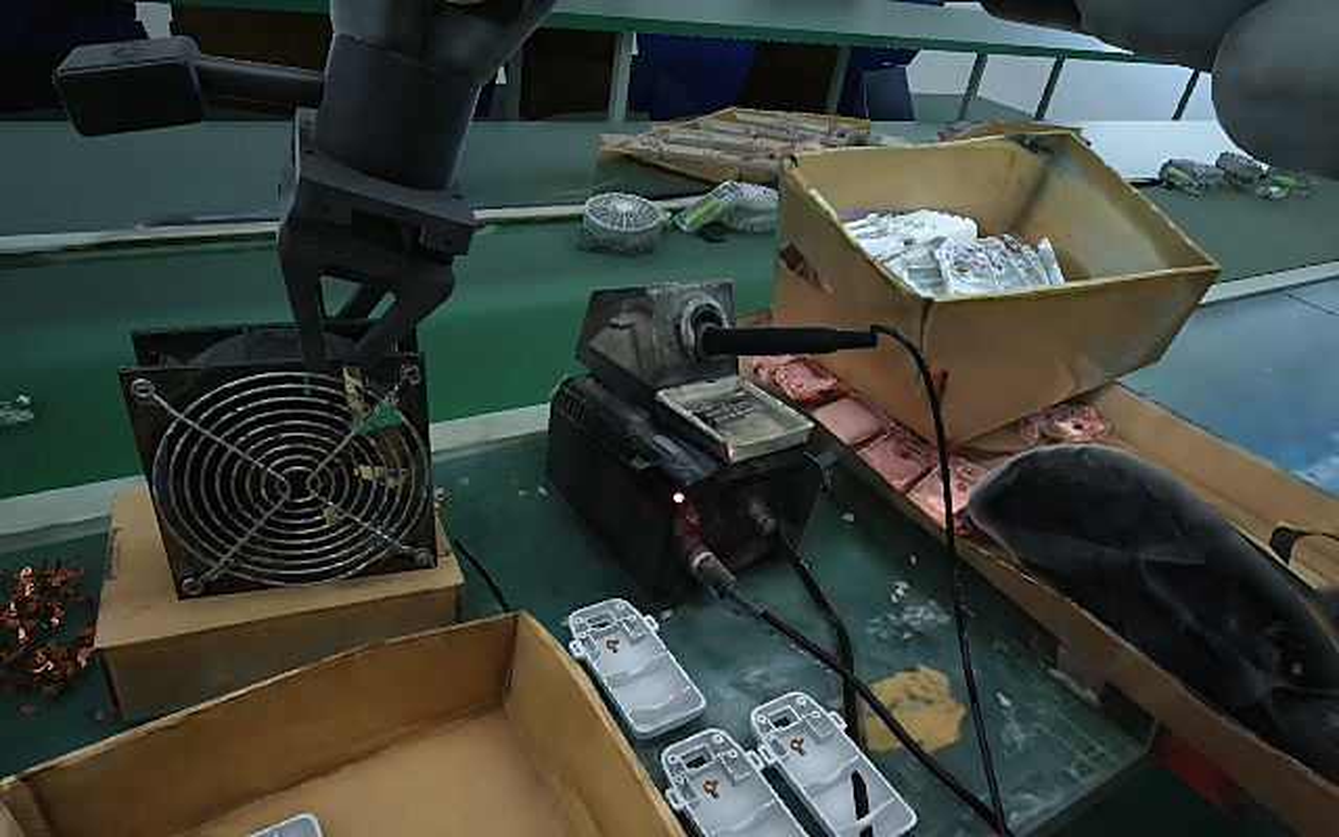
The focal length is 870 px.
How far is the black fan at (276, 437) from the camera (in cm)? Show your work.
Actual size: about 12.9 cm
Edges: (268, 322), (288, 585)
Size in the image = sqrt((288 - 268)^2 + (585 - 322)^2) = 264 px
Distance from the camera = focal length * actual size / size in the image = 870 * 12.9 / 264 = 42.5 cm
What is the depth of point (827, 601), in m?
0.54
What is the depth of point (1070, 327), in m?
0.65
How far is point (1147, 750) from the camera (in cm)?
48.7
